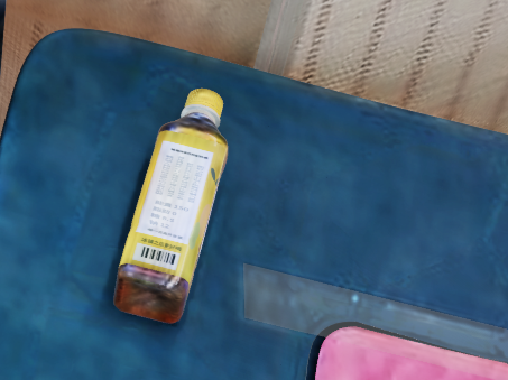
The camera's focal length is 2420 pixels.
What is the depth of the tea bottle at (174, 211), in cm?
192.9
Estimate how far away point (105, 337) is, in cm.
192.3
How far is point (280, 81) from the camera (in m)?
2.10
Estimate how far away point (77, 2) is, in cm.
237.8
